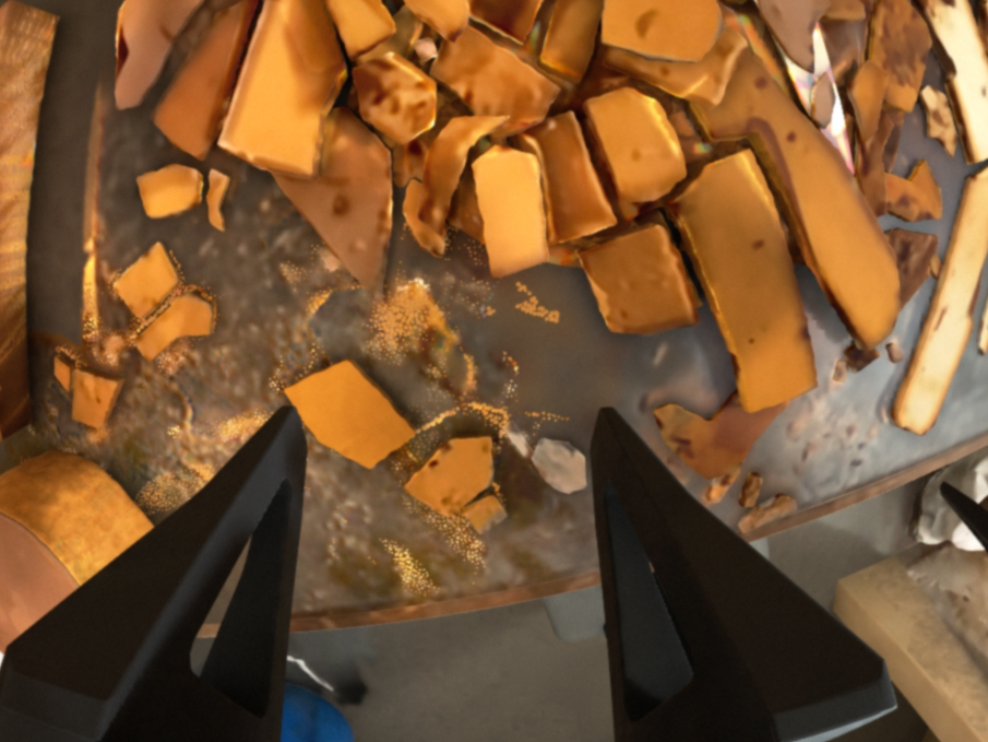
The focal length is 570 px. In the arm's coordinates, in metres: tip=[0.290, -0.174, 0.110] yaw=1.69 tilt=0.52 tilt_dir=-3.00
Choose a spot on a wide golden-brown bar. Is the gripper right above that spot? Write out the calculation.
Wide golden-brown bar: pixel (737, 210)
Going straight down, the gripper lands at: (459, 312)
Gap right in the image ≈ 0.125 m
Gap up in the image ≈ 0.052 m
Image right, in the arm's axes = (cos(yaw), sin(yaw)) = (cos(1.69), sin(1.69)) = (-0.119, 0.993)
Image up, in the arm's axes = (-sin(yaw), cos(yaw)) = (-0.993, -0.119)
Move = gap right × image right + gap up × image up = 0.125 × (-0.119, 0.993) + 0.052 × (-0.993, -0.119) = (-0.067, 0.118) m
New position = tip + move = (0.290, -0.174) + (-0.067, 0.118) = (0.223, -0.056) m
Length of the move = √((-0.067)² + 0.118²) = 0.136 m
Lined up (within 0.02 m)? 0.136 ≥ 0.02, so no
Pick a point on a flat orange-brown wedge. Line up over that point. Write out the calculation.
Flat orange-brown wedge: pixel (191, 99)
Going straight down, the gripper lands at: (459, 312)
Gap right in the image ≈ -0.136 m
Gap up in the image ≈ 0.110 m
Image right, in the arm's axes = (cos(yaw), sin(yaw)) = (cos(1.69), sin(1.69)) = (-0.119, 0.993)
Image up, in the arm's axes = (-sin(yaw), cos(yaw)) = (-0.993, -0.119)
Move = gap right × image right + gap up × image up = -0.136 × (-0.119, 0.993) + 0.110 × (-0.993, -0.119) = (-0.093, -0.148) m
New position = tip + move = (0.290, -0.174) + (-0.093, -0.148) = (0.197, -0.322) m
Length of the move = √((-0.093)² + (-0.148)²) = 0.175 m
Lined up already (within 0.02 m)? 0.175 ≥ 0.02, so no
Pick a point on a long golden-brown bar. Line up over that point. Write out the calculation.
Long golden-brown bar: pixel (807, 195)
Going straight down, the gripper lands at: (459, 312)
Gap right in the image ≈ 0.163 m
Gap up in the image ≈ 0.063 m
Image right, in the arm's axes = (cos(yaw), sin(yaw)) = (cos(1.69), sin(1.69)) = (-0.119, 0.993)
Image up, in the arm's axes = (-sin(yaw), cos(yaw)) = (-0.993, -0.119)
Move = gap right × image right + gap up × image up = 0.163 × (-0.119, 0.993) + 0.063 × (-0.993, -0.119) = (-0.082, 0.154) m
New position = tip + move = (0.290, -0.174) + (-0.082, 0.154) = (0.208, -0.020) m
Length of the move = √((-0.082)² + 0.154²) = 0.174 m
Lined up already (within 0.02 m)? 0.174 ≥ 0.02, so no
